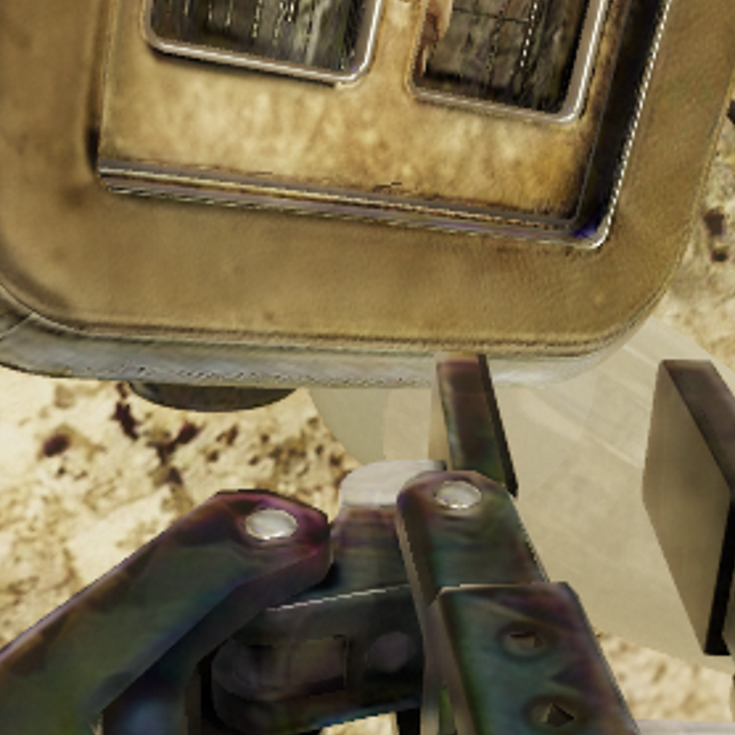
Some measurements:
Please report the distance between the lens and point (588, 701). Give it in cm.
Point (588, 701) sits about 8.9 cm away.
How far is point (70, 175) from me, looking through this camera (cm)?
Looks like 20.6 cm.
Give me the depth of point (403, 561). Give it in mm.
Roughly 124 mm.
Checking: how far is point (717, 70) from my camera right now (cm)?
It's 26.9 cm away.
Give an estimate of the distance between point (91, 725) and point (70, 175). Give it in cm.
It's about 13.1 cm.
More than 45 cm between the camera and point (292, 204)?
nope
